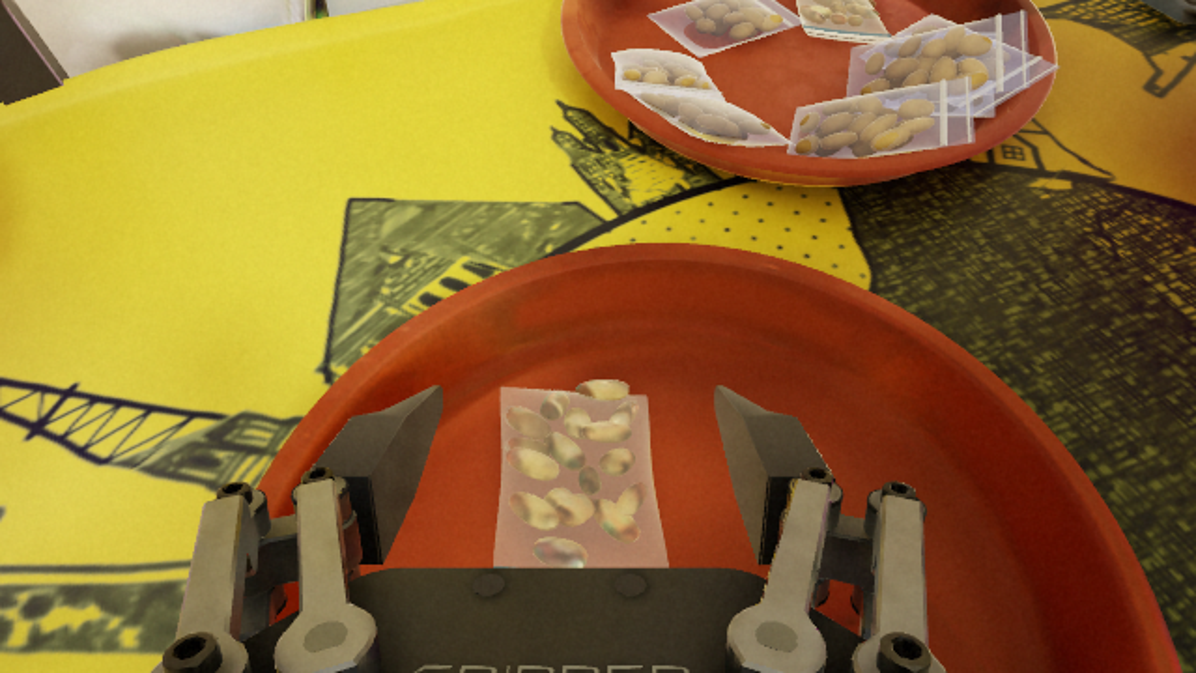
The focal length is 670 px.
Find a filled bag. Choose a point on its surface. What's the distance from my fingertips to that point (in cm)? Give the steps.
Where the fingertips would meet: at (578, 383), depth ≈ 18.7 cm
Filled bag: at (684, 113), depth ≈ 28.2 cm
Ahead = object depth - fingertip depth = 28.2 - 18.7 = 9.5 cm
Right of the fingertips ≈ 4.2 cm
Down from the fingertips ≈ -10.8 cm
Distance = √(ahead² + right² + down²) = √(9.5² + 4.2² + (-10.8)²) = 15.0 cm
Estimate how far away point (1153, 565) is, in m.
0.211
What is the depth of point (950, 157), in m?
0.284
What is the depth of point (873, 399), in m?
0.241
